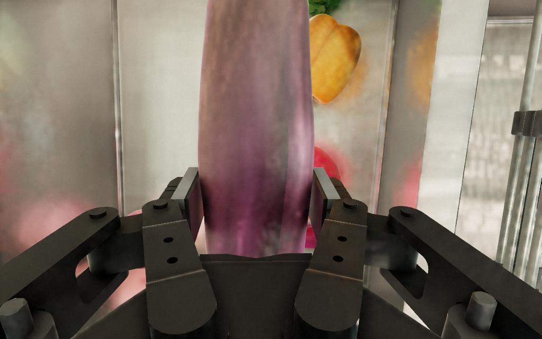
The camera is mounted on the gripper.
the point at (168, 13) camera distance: 418 mm.
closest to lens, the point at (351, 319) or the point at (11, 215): The point at (351, 319).
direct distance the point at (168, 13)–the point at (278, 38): 365 mm.
